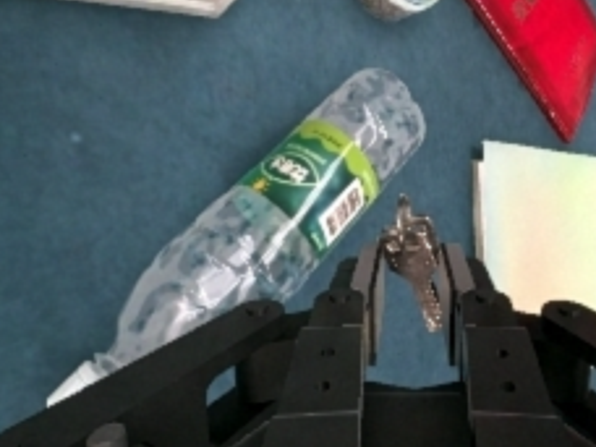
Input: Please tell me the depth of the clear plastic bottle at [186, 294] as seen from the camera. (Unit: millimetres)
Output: 220
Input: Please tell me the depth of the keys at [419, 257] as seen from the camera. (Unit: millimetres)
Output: 145
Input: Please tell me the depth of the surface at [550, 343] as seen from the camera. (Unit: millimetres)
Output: 97
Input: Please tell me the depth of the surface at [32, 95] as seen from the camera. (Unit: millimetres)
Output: 241
